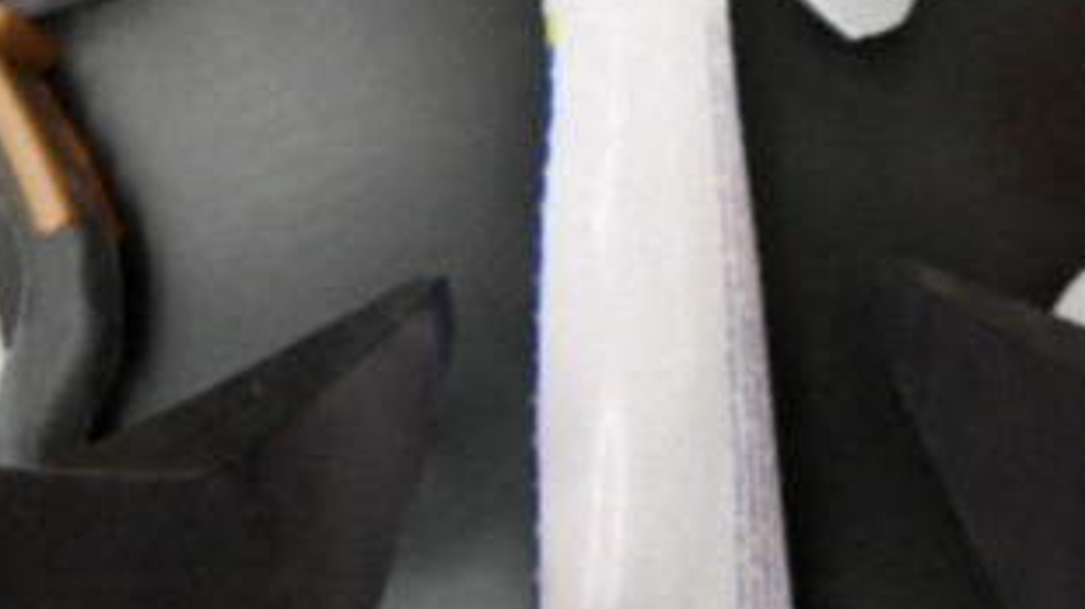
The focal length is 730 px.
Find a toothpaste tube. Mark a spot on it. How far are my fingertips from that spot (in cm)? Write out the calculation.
Where the fingertips would meet: pixel (666, 302), depth: about 11.0 cm
Toothpaste tube: pixel (684, 383), depth: about 9.9 cm
Forward = object depth - fingertip depth = 9.9 - 11.0 = -1.1 cm
Right of the fingertips: about 0.2 cm
Down from the fingertips: about 1.0 cm
Straight-line distance = sqrt(forward^2 + right^2 + down^2) = sqrt((-1.1)^2 + 0.2^2 + 1.0^2) = 1.5 cm
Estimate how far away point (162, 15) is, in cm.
15.1
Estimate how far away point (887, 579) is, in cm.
12.3
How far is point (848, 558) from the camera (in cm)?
12.4
